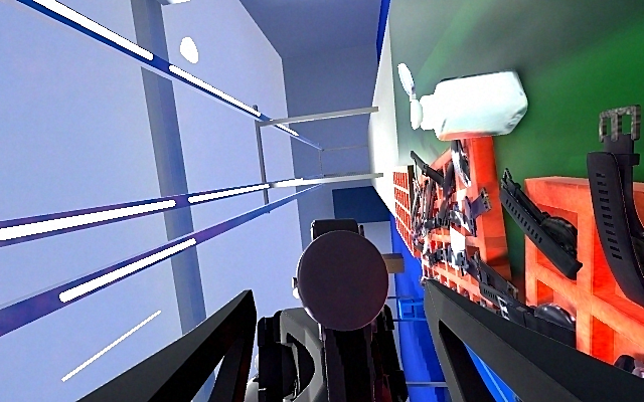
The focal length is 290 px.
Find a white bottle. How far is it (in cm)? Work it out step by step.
Position in the image: (462, 104)
Endpoints: (460, 138), (463, 75)
Span in the image = √((463 − 460)² + (138 − 75)²) = 63 px
Real span ≈ 7.3 cm
Depth = focal length × real span / span in the image = 290 × 7.3 / 63 = 33.6 cm
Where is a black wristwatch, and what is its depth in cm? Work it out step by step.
Position in the image: (619, 219)
Endpoints: (613, 108), (617, 283)
Span in the image = √((617 − 613)² + (283 − 108)²) = 175 px
Real span ≈ 11.0 cm
Depth = focal length × real span / span in the image = 290 × 11.0 / 175 = 18.2 cm
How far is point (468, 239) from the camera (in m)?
0.457
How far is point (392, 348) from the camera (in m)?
0.217
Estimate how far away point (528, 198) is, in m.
0.272
